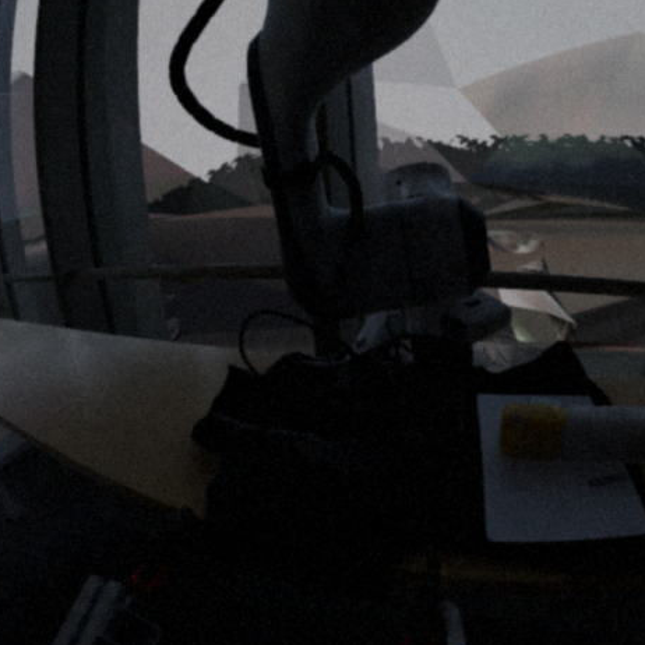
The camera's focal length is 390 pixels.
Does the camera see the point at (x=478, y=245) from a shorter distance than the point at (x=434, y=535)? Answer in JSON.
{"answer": true}
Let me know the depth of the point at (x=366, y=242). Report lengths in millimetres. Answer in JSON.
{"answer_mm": 297}
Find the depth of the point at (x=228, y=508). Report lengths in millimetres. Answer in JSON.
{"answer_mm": 384}
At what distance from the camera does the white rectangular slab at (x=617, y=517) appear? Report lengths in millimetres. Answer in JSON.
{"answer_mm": 303}
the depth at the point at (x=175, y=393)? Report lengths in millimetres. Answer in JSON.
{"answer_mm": 711}
